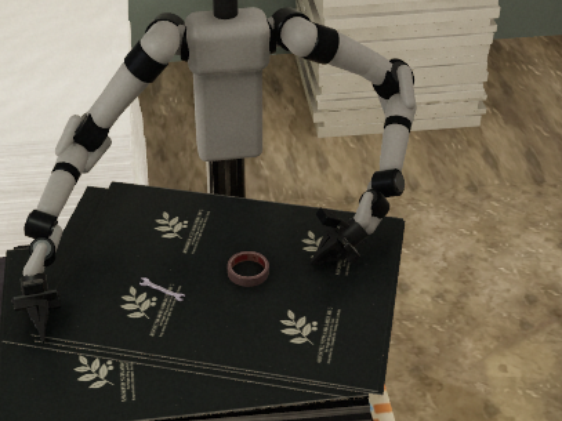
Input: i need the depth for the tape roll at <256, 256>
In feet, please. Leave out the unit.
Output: 7.6
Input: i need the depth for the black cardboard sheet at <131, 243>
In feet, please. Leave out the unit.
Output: 7.8
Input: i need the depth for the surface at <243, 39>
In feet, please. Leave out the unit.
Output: 7.7
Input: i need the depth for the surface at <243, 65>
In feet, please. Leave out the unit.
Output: 7.8
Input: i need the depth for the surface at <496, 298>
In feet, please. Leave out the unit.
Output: 11.5
